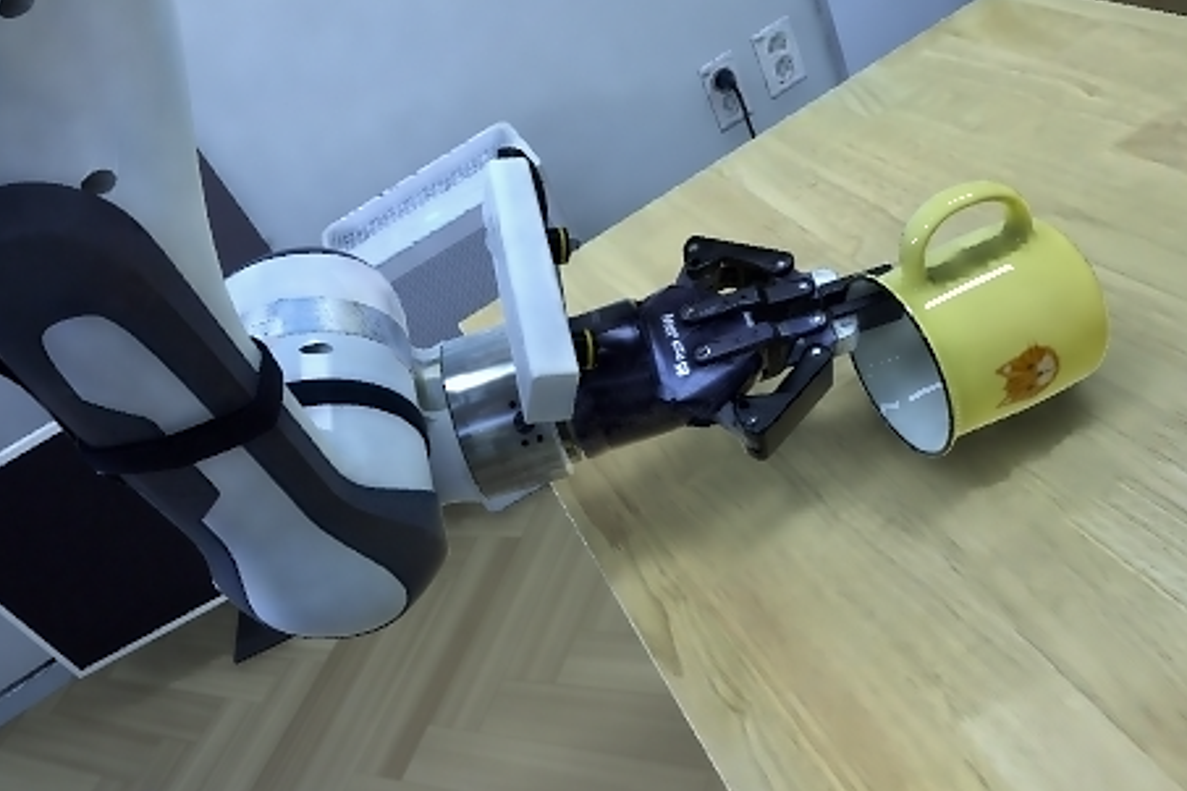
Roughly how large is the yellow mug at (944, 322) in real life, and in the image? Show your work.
True size ~ 11.8 cm
Endpoints: (857, 370), (1078, 249)
Size in the image = sqrt((1078 - 857)**2 + (370 - 249)**2) = 252 px
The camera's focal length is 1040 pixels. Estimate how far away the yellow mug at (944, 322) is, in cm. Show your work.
Distance = focal length * true size / size in the image = 1040 * 11.8 / 252 = 48.7 cm
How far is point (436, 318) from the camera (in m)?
1.563
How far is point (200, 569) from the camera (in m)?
1.715
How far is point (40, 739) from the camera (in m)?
1.999
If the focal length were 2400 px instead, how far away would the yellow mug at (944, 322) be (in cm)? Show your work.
Distance = focal length * true size / size in the image = 2400 * 11.8 / 252 = 112.4 cm
